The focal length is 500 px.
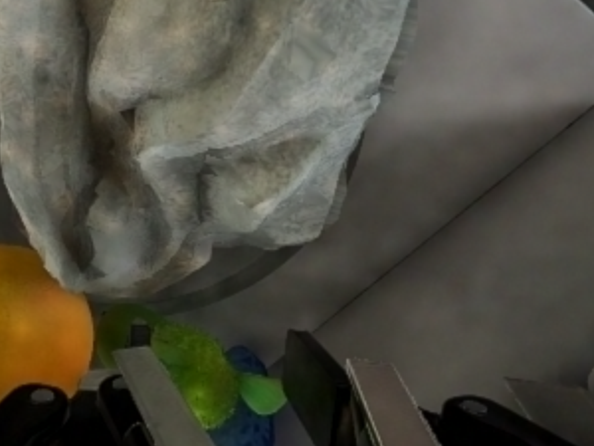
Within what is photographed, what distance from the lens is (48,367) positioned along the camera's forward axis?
136mm

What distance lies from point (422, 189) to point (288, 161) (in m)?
0.086

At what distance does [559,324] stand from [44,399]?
0.490 ft

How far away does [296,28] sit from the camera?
0.108m

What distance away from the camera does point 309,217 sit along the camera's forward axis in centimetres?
15.5

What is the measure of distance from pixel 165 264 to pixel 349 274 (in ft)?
0.285

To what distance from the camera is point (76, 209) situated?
0.135 metres

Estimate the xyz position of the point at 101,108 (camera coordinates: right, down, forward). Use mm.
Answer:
(-55, -32, 130)

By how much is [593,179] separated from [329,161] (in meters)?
0.091

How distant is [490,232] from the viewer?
0.683 ft

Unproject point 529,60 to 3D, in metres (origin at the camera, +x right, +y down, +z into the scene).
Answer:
(0.063, -0.049, 0.185)

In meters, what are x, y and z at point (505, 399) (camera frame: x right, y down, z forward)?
(0.056, 0.053, 0.179)

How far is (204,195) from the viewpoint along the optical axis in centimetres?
14.7

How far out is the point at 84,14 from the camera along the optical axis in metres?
0.117

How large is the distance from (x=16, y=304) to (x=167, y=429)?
0.079 metres

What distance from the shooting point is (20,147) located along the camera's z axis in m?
0.123

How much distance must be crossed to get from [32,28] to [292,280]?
5.73 inches

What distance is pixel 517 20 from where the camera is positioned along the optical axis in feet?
0.574
